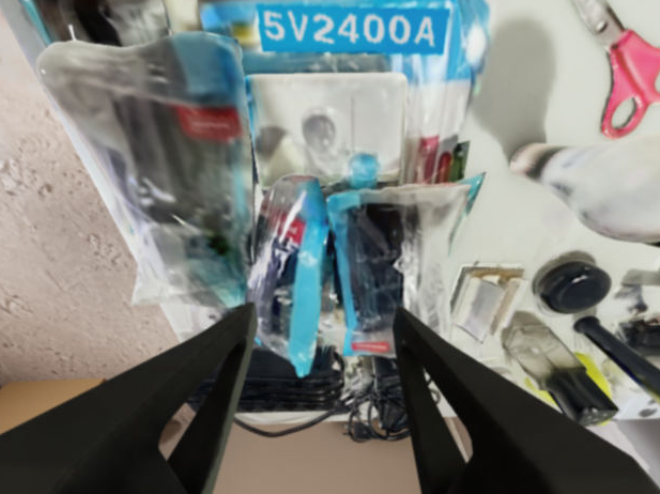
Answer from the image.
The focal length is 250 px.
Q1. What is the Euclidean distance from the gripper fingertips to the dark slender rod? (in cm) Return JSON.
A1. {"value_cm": 32}

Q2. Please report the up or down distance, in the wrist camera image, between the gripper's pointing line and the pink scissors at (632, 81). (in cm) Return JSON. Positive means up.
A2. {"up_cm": 10}

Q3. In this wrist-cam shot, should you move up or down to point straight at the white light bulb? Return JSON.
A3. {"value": "up"}

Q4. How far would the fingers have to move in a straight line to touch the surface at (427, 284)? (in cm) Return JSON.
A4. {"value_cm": 8}

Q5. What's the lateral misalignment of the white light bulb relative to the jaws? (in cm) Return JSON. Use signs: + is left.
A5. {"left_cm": -14}

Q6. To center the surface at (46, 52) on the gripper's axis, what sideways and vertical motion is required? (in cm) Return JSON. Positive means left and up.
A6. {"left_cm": 13, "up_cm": 11}

